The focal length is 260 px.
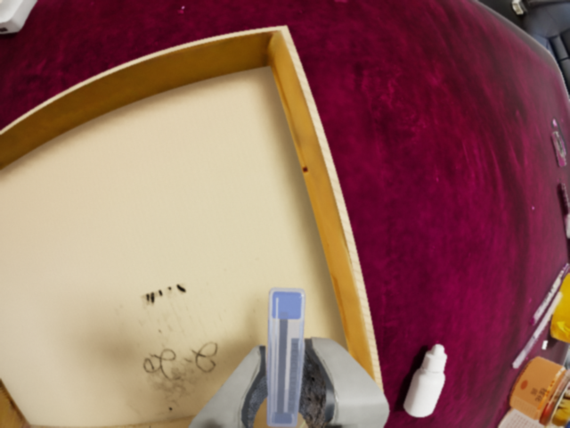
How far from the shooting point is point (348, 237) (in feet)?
0.37

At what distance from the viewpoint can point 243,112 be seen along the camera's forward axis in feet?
0.46

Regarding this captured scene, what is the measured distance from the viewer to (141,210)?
130 mm

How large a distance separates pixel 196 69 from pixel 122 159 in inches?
2.53

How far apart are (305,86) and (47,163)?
0.16 meters

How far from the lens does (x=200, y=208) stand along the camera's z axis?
0.447 ft

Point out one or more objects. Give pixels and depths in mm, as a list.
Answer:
- small white dropper bottle (417, 401): 148 mm
- whitish pen (552, 292): 212 mm
- orange jar (529, 383): 186 mm

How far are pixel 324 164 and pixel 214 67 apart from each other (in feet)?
0.27

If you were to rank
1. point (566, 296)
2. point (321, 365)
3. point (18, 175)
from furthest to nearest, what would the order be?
point (566, 296) > point (18, 175) > point (321, 365)

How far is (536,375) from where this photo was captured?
18.4cm

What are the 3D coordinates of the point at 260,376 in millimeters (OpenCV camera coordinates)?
(-9, 59, 83)

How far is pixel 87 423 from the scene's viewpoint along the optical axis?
115 millimetres

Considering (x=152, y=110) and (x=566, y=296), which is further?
(x=566, y=296)

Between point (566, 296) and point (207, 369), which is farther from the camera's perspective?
point (566, 296)

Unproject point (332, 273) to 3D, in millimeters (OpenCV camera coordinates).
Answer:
(27, 34, 145)

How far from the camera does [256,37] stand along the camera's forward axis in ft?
0.36

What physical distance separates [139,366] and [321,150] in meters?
0.16

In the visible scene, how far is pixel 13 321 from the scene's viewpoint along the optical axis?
0.11 m
